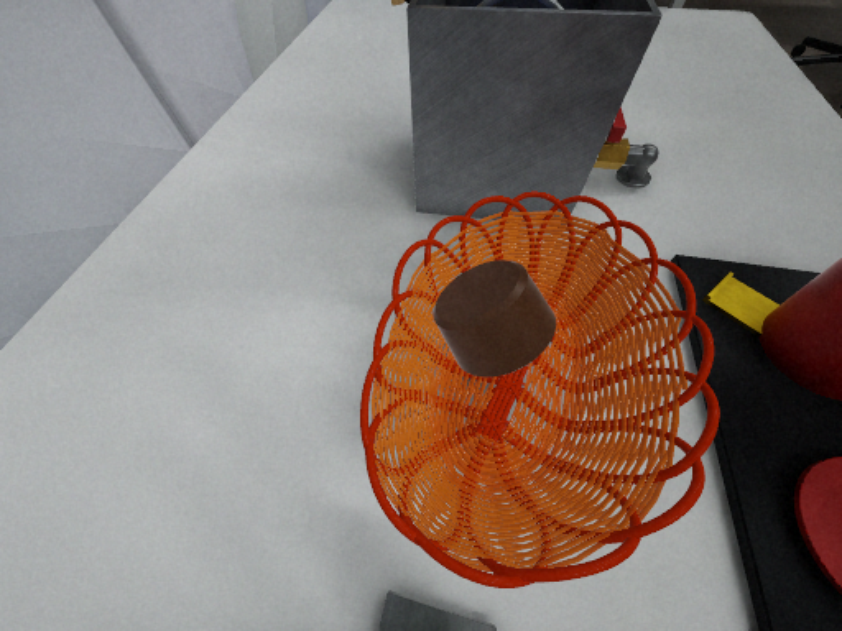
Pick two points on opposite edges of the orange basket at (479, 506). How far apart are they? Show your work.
Real size ≈ 17.5 cm
Edges: (519, 195), (555, 581)
Apparent size = sqrt((555 - 519)^2 + (581 - 195)^2) = 388 px
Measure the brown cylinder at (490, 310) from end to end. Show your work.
Real size ≈ 5.7 cm
Edges: (468, 269), (521, 368)
Apparent size = sqrt((521 - 468)^2 + (368 - 269)^2) = 112 px
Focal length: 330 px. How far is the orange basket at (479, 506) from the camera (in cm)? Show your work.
Distance = focal length * real size / apparent size = 330 * 17.5 / 388 = 14.9 cm
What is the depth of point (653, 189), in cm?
26.6
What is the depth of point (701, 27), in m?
0.428
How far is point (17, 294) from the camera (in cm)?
21.0
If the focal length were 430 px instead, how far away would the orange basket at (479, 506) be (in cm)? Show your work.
Distance = focal length * real size / apparent size = 430 * 17.5 / 388 = 19.4 cm
